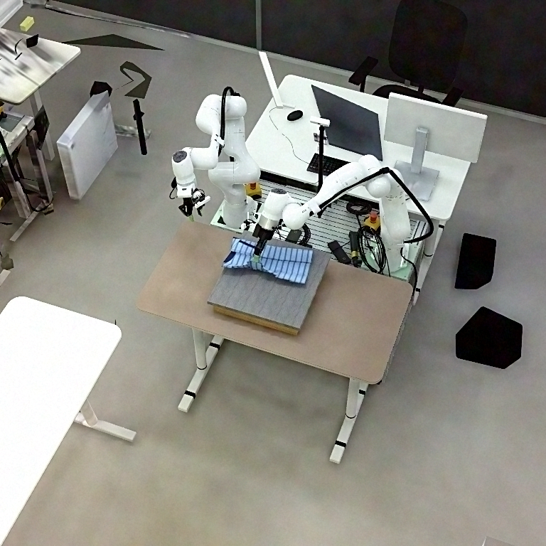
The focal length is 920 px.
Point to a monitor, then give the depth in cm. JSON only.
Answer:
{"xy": [420, 124], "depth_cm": 473.4}

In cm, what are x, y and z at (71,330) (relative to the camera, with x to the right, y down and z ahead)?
(-92.1, 26.2, 422.6)

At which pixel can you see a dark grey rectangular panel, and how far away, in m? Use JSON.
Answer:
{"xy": [352, 125], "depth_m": 5.185}

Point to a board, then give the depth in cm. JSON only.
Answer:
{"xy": [242, 293], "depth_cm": 423.6}

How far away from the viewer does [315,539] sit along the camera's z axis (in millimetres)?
4529

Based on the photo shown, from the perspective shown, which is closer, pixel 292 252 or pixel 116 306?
pixel 292 252

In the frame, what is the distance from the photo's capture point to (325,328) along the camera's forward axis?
4.22 m

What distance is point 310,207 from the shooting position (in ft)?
13.22

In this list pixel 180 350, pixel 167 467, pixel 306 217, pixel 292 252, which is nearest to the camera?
pixel 306 217

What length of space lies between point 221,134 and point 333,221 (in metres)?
0.90

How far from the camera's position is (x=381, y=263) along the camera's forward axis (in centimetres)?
446.5

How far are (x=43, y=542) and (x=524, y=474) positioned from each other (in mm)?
2438

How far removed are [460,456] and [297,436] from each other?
0.85 meters

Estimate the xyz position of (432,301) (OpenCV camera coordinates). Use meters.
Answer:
(0.942, 0.166, 5.455)

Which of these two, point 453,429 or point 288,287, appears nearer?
point 288,287

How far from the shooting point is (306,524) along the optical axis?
15.019 feet

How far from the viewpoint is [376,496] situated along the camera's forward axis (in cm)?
467.1

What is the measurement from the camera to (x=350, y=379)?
459.8 centimetres

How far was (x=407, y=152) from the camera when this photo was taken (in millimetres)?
5068

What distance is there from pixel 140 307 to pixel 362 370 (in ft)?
3.51
